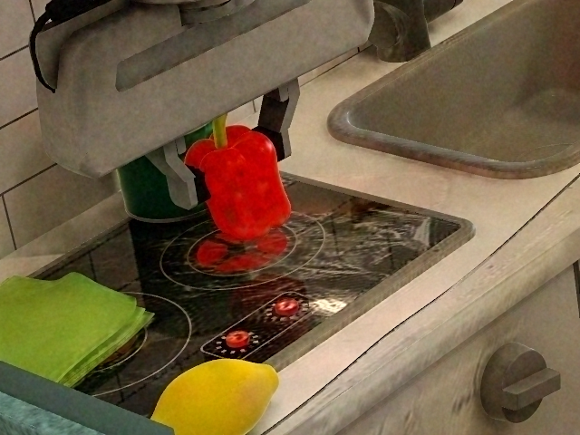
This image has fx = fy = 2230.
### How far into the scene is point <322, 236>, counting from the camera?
121.4 centimeters

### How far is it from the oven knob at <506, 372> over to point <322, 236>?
13.2 centimeters

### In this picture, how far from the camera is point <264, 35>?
115.2 centimeters

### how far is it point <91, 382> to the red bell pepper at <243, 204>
12.9 centimeters

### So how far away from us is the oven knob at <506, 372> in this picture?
115.4 centimeters

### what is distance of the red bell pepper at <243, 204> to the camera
116.9 centimeters

